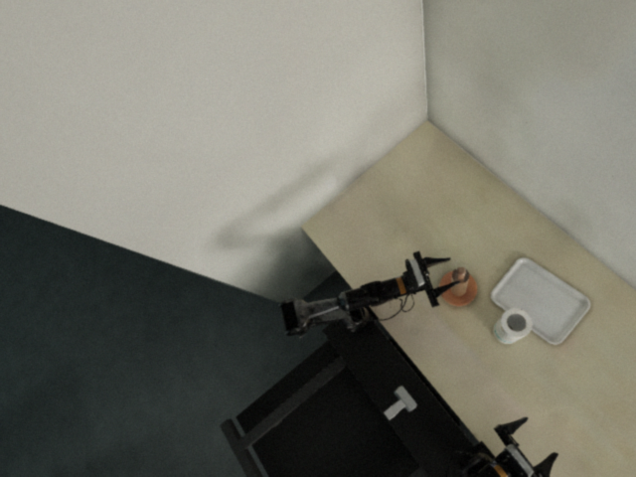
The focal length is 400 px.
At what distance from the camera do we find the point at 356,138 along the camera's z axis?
1.450 m

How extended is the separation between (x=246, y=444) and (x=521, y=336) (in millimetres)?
1047

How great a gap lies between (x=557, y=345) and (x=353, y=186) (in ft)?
3.093

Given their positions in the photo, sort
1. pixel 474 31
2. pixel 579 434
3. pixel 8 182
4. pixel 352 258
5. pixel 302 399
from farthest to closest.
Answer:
pixel 352 258
pixel 302 399
pixel 579 434
pixel 474 31
pixel 8 182

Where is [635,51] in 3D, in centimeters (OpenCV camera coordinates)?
(57.1, -33.7, 71.1)

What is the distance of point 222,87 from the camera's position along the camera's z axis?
93.4 centimetres

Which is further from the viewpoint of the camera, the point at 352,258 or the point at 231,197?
the point at 352,258

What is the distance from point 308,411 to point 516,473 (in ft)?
2.468

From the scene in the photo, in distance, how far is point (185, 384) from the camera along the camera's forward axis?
2.469 m

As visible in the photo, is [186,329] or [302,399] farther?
[186,329]

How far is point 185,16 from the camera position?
0.762 m

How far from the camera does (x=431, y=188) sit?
5.192ft

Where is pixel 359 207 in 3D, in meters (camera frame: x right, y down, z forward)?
(0.172, -0.131, 1.652)

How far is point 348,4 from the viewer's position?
97.4cm

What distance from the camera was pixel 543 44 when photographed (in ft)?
2.865

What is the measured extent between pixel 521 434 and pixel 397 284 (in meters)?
0.667

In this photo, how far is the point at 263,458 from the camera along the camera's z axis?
5.001 feet
